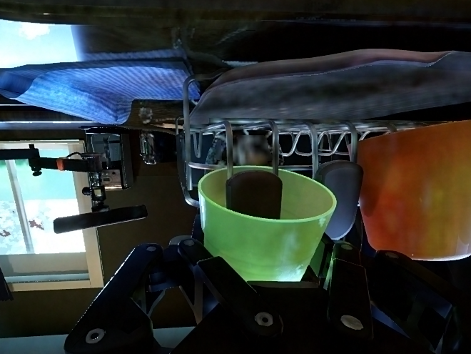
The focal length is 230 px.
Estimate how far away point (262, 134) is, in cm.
20.6
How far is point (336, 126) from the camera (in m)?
0.18
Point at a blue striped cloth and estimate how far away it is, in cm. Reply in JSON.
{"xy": [70, 93], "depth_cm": 23.7}
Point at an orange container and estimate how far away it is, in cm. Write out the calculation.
Position in the image: (419, 171)
Edge pixels: (426, 126), (426, 260)
Size in the image = 260 - 126 = 134 px
True size: about 8.3 cm
Depth = focal length * true size / size in the image = 230 * 8.3 / 134 = 14.2 cm
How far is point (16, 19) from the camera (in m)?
0.12
